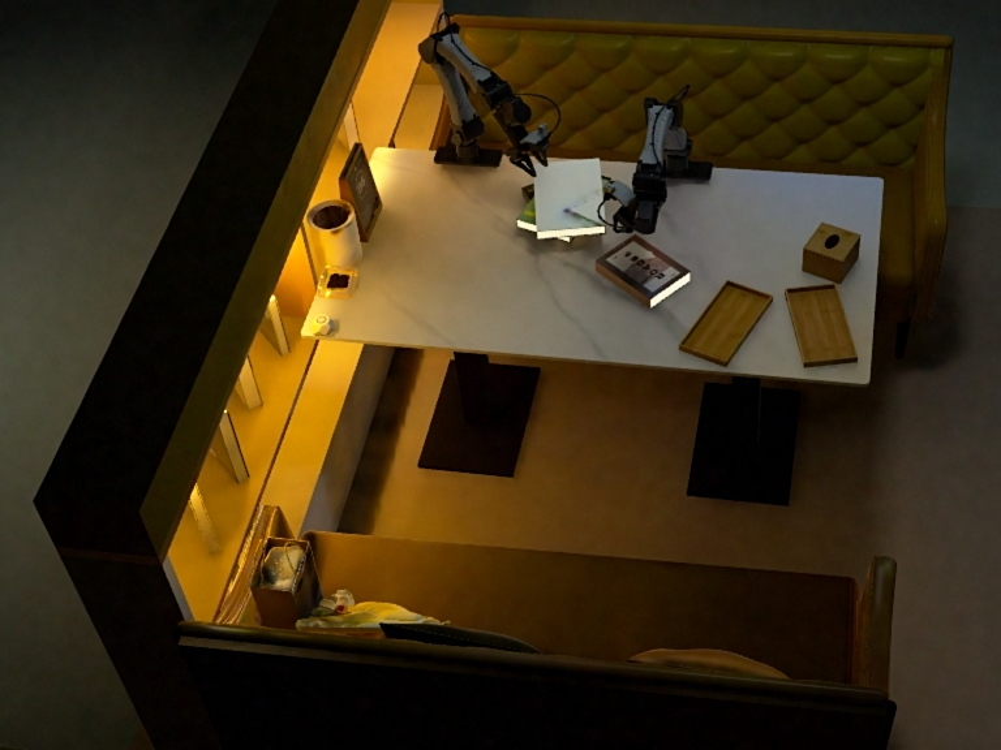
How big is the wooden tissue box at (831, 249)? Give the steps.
Actual size: about 14.4 cm
Opposite edges: (822, 278), (839, 227)
Apparent size = sqrt((839 - 822)^2 + (278 - 227)^2) = 54 px
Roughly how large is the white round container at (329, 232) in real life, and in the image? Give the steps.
Actual size: about 18.6 cm
Opposite edges: (327, 200), (340, 266)
Apparent size = sqrt((340 - 327)^2 + (266 - 200)^2) = 67 px
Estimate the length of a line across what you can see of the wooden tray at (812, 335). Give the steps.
Actual size: about 14.2 cm
Opposite edges: (795, 332), (847, 318)
Apparent size = sqrt((847 - 795)^2 + (332 - 318)^2) = 54 px
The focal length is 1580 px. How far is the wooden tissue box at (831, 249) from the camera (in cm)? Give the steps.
Distance = focal length * actual size / apparent size = 1580 * 14.4 / 54 = 421.3 cm
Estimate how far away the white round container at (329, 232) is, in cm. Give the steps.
Distance = focal length * actual size / apparent size = 1580 * 18.6 / 67 = 438.6 cm
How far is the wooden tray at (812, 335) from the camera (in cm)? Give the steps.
Distance = focal length * actual size / apparent size = 1580 * 14.2 / 54 = 415.5 cm
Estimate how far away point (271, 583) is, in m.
3.750
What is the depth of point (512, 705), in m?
3.436
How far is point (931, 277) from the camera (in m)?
4.641
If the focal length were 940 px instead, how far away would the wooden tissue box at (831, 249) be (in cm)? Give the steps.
Distance = focal length * actual size / apparent size = 940 * 14.4 / 54 = 250.7 cm
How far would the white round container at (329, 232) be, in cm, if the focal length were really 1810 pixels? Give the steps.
Distance = focal length * actual size / apparent size = 1810 * 18.6 / 67 = 502.5 cm
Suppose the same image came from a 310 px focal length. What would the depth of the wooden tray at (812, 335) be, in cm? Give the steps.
Distance = focal length * actual size / apparent size = 310 * 14.2 / 54 = 81.5 cm
